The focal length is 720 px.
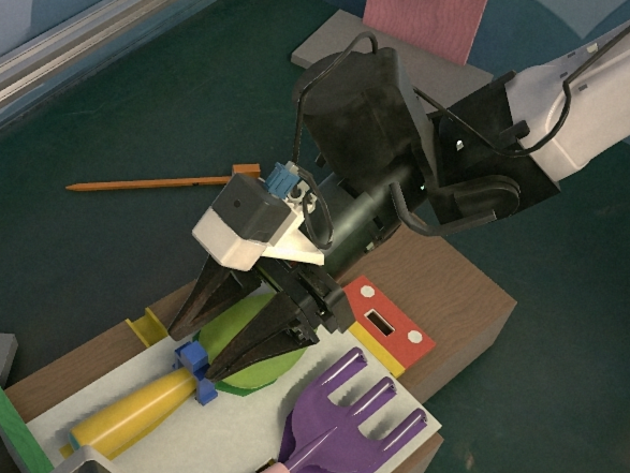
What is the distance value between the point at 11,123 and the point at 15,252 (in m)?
0.21

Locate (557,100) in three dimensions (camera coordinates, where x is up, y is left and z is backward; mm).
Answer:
(83, -148, -435)

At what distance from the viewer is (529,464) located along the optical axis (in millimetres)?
604

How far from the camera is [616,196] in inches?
32.68

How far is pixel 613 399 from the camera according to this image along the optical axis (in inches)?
25.79

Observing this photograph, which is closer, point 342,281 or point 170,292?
point 342,281

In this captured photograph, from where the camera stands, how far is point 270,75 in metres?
0.89

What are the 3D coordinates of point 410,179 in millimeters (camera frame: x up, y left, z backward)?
(39, -66, -492)

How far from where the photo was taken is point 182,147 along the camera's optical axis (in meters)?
0.79

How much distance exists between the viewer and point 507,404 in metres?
0.64

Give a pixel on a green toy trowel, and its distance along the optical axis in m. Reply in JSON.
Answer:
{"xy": [121, 430], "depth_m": 0.465}

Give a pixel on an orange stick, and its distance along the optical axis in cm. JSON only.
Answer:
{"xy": [246, 170], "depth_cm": 75.6}

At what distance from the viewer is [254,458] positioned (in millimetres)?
487

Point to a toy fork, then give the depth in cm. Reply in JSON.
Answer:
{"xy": [334, 433], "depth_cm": 48.4}

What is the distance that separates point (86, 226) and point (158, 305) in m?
0.19

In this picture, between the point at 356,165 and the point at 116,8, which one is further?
the point at 116,8

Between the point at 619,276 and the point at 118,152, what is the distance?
548 millimetres

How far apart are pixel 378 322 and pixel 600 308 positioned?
26.8 centimetres

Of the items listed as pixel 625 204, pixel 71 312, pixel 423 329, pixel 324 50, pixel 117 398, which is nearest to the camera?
pixel 117 398

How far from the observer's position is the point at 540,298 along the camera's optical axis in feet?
2.36
